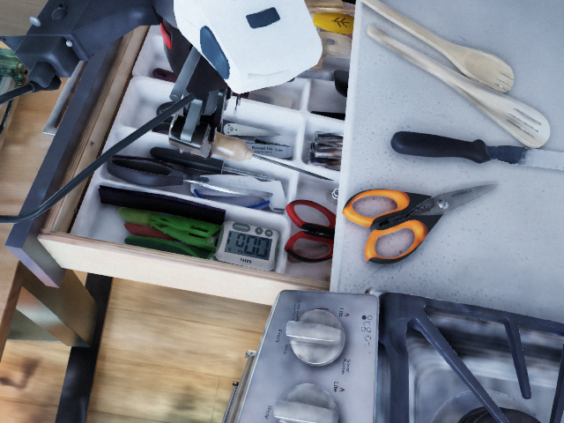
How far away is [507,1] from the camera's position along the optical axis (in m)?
0.757

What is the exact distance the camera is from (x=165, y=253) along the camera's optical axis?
543 mm

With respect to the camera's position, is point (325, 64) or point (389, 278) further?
point (325, 64)

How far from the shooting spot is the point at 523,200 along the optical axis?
0.578 m

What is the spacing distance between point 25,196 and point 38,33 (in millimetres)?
423

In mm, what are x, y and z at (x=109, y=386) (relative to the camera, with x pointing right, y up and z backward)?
(-464, -471, -1216)

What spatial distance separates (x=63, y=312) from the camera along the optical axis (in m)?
0.939

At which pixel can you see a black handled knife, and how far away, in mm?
(447, 145), 574 mm

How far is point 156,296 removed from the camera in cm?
134.1

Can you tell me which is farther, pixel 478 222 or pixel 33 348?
pixel 33 348

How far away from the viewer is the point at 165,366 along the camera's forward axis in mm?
1261

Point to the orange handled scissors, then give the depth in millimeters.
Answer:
[452,203], 550 millimeters

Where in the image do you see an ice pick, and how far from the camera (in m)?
[231, 152], 0.465 m

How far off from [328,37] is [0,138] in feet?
1.790

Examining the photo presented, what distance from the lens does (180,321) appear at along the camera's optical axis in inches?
51.98

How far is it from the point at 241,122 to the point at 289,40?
0.478m

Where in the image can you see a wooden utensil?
[522, 126]

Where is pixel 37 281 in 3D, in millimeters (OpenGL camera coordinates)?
(-422, -121, -780)

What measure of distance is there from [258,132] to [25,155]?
346 mm

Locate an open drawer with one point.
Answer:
[43, 238]

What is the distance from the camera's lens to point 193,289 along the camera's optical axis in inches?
24.64

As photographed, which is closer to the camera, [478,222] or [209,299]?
[478,222]
